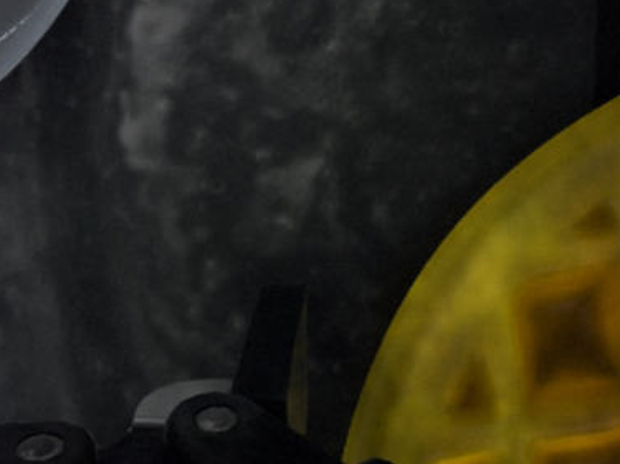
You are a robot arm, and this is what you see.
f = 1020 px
Give me the depth of the surface at [306, 146]. Tell me briefly. Answer: Depth: 0.186 m.
Of the surface at [515, 269] and the surface at [462, 151], which is a longer way from the camera? Tell me briefly. Answer: The surface at [462, 151] sits farther back.
Please tell me whether the surface at [235, 271] or the surface at [243, 440] is farther from the camera. Tell me briefly. Answer: The more distant is the surface at [235, 271].
Determine whether the surface at [599, 433] is located at a distance greater than 0.1 m from the camera. Answer: yep
How far is the surface at [248, 436] from where the picture was taken? Tell me briefly. Answer: Maybe 0.112 m.
